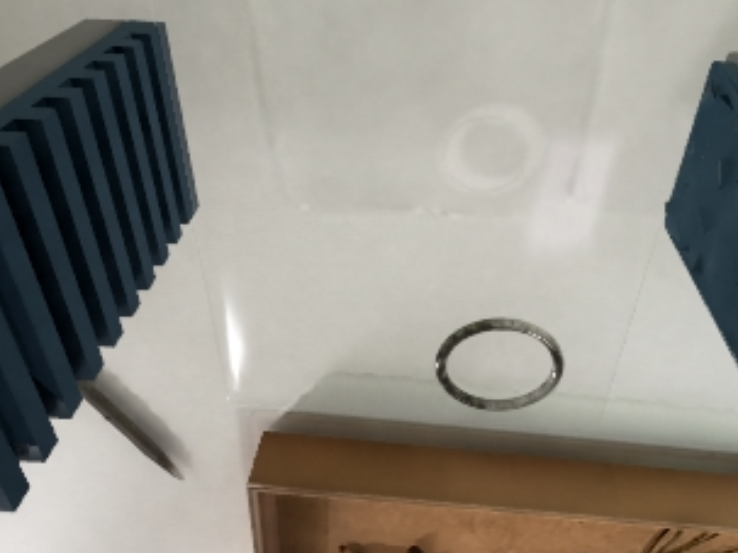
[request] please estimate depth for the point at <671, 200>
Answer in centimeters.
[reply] 7.1
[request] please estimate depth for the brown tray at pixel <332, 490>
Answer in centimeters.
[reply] 17.7
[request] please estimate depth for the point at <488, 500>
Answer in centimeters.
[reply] 17.4
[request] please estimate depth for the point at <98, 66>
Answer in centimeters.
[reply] 5.7
